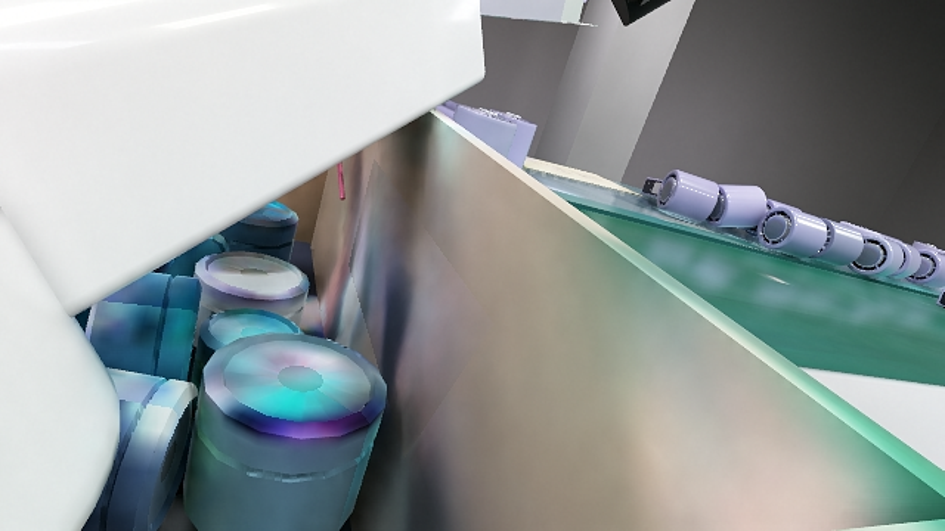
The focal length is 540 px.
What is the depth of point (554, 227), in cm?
6.9
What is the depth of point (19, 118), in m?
0.049
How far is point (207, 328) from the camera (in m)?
0.099
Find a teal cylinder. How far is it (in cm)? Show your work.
Position in the image: (324, 409)
Opposite edges: (193, 422), (370, 452)
Size in pixels = √((370 - 193)² + (452 - 422)²) = 180 px
True size ≈ 2.6 cm
Distance from the camera = focal length × true size / size in pixels = 540 × 2.6 / 180 = 7.8 cm
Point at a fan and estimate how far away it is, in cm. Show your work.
Position in the image: (678, 198)
Opposite edges: (673, 213), (687, 172)
Size in pixels = √((687 - 673)² + (213 - 172)²) = 43 px
True size ≈ 5.5 cm
Distance from the camera = focal length × true size / size in pixels = 540 × 5.5 / 43 = 69.1 cm
